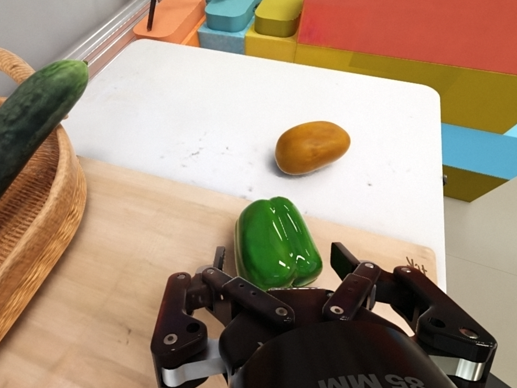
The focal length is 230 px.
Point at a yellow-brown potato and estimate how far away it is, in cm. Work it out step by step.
Location: (301, 152)
Opposite edges: (275, 159), (347, 132)
Size in pixels = √((347 − 275)² + (159 − 132)²) = 77 px
Real size ≈ 9.2 cm
Distance from the camera = focal length × real size ÷ size in pixels = 230 × 9.2 ÷ 77 = 27.5 cm
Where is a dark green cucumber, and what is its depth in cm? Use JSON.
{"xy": [0, 142], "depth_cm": 20.3}
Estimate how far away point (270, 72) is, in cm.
42.4
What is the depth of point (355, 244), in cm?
24.2
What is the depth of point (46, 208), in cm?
18.9
